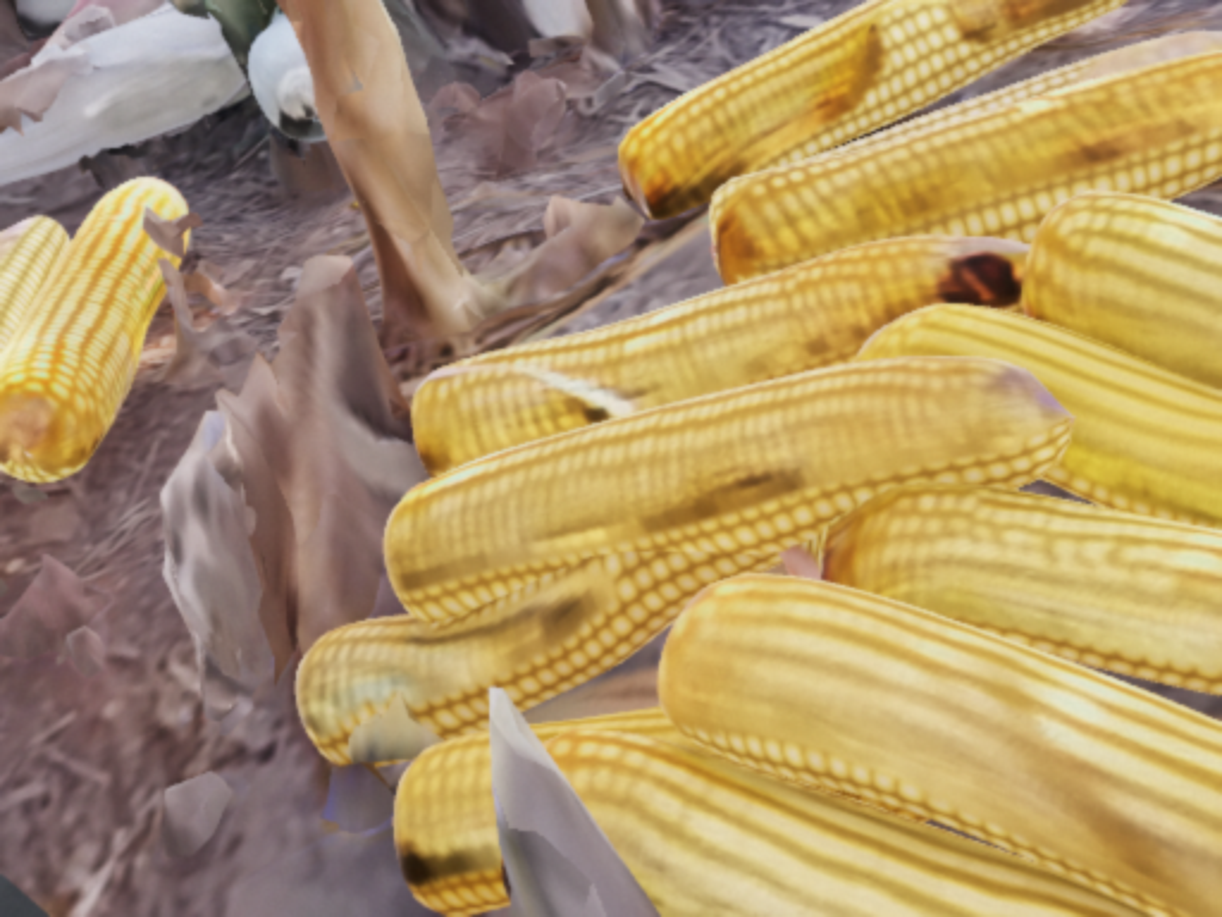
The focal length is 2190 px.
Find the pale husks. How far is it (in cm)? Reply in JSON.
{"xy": [204, 593], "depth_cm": 75.0}
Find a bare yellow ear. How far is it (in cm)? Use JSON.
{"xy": [743, 464], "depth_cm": 62.5}
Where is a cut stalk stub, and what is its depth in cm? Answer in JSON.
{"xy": [328, 27], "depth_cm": 81.9}
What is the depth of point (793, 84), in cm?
88.6
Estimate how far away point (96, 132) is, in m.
1.19
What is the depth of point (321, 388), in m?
0.80
